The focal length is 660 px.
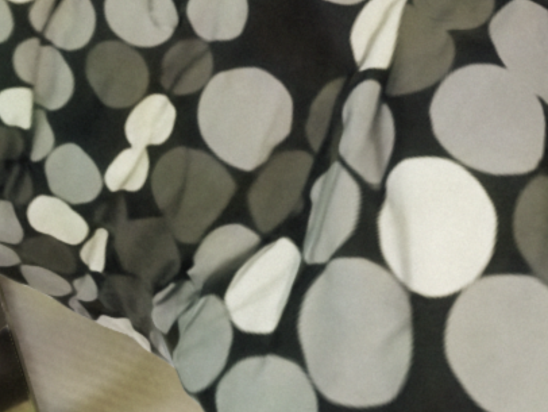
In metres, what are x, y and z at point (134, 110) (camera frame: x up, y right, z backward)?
(0.079, -0.113, -0.555)

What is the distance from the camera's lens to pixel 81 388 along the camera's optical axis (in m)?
1.31

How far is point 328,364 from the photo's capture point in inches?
19.34

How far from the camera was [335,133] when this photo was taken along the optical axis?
55.3 centimetres

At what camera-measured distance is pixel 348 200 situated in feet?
1.66

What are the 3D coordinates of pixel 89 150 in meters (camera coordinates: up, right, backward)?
(0.047, -0.152, -0.571)

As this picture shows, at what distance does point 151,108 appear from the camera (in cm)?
56.3

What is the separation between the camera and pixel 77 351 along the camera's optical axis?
1.30m

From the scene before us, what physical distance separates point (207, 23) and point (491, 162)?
253 mm

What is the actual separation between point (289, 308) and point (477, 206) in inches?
6.39

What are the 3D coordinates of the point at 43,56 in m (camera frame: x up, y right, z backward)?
(0.122, -0.184, -0.548)

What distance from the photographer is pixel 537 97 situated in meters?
0.51

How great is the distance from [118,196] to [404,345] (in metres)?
0.29

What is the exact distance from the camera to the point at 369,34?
55.6 cm

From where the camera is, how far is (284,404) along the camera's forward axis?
504 millimetres

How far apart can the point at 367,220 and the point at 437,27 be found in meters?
0.18
